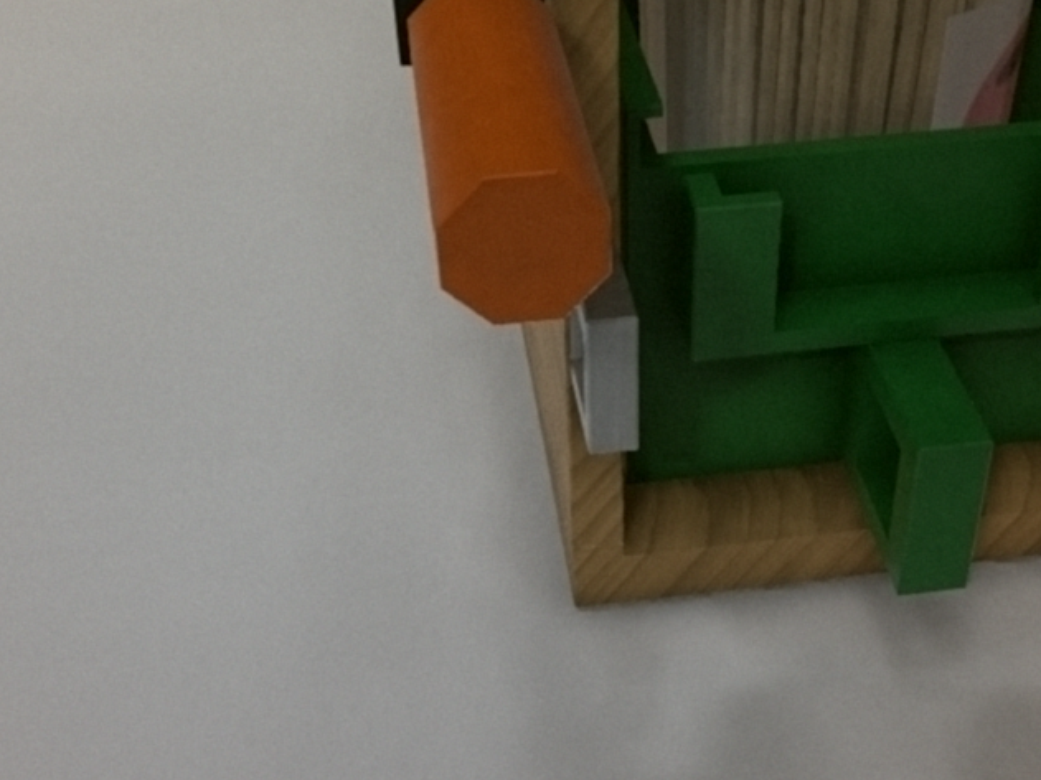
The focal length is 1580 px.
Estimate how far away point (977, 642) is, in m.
0.186
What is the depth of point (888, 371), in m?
0.170
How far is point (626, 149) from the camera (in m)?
0.163
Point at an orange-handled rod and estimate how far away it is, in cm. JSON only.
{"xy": [513, 162], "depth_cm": 10.5}
